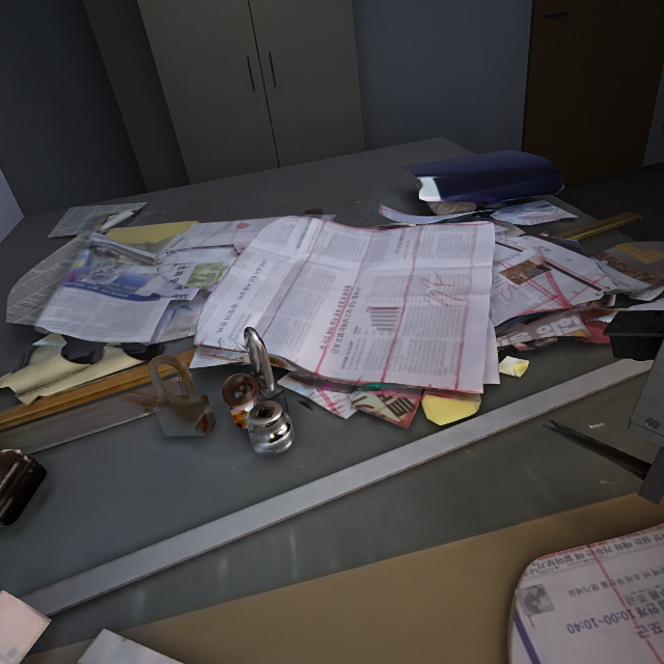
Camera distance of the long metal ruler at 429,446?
46.6 cm
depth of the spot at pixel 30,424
57.3 cm
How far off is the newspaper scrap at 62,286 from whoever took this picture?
77.0 cm
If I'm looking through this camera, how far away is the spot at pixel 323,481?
44.8 cm
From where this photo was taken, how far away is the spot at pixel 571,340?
57.5 cm
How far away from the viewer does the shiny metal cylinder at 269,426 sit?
47.1 cm
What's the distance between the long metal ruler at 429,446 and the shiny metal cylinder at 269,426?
15.0 cm
